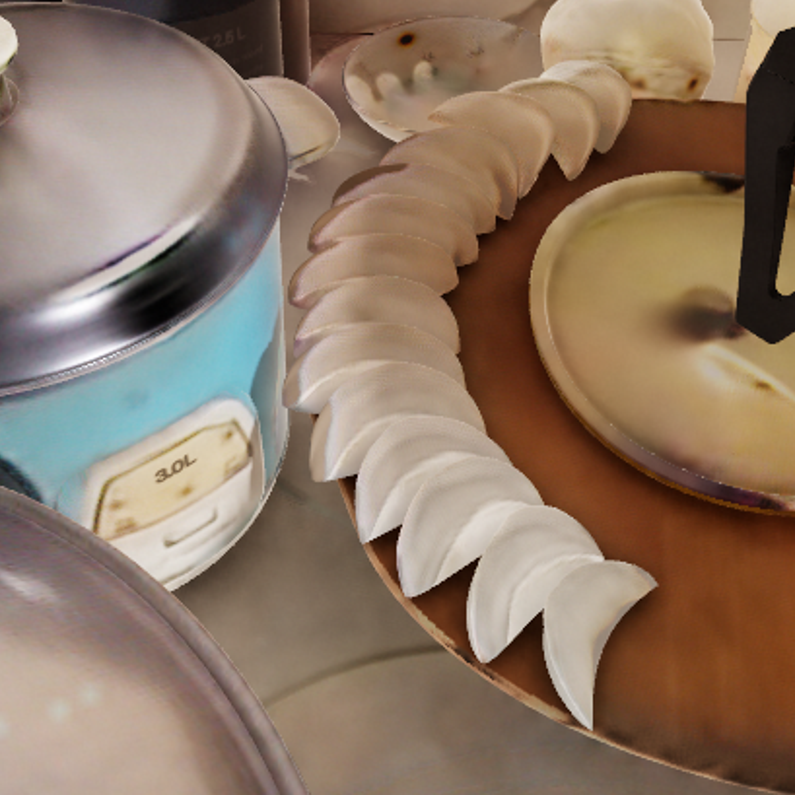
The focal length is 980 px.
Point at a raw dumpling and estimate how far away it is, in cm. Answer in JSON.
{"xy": [621, 584], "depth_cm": 34.8}
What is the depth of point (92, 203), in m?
0.366
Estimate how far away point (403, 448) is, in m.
0.380
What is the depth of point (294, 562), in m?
0.526
